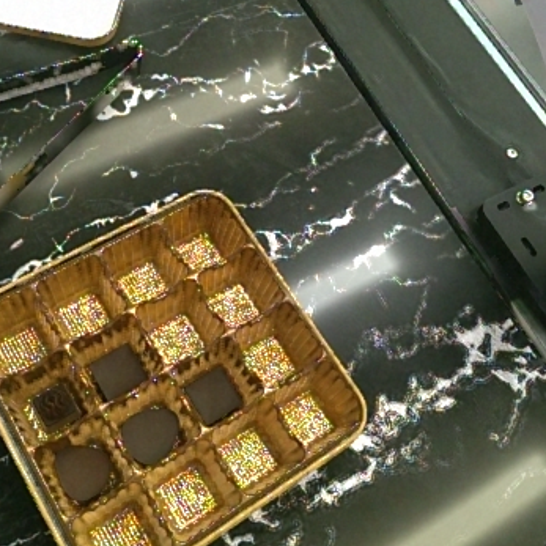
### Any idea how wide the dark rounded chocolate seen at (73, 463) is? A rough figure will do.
3 centimetres

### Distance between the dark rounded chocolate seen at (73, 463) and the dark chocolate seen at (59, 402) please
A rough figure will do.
4 centimetres

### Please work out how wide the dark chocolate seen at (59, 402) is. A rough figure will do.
2 centimetres

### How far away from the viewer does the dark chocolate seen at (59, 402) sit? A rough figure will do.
43 centimetres

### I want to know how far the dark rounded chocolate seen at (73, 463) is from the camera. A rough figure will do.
43 centimetres

